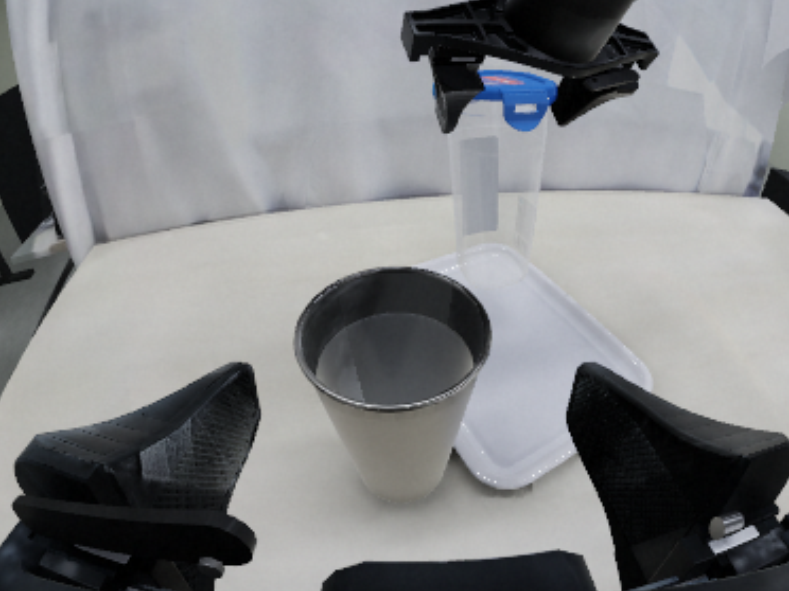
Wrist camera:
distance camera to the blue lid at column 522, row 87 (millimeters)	225
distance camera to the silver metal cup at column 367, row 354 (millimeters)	207
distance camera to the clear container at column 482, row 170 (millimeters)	270
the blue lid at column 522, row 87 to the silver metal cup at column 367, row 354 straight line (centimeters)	19.2
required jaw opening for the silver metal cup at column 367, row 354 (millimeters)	84
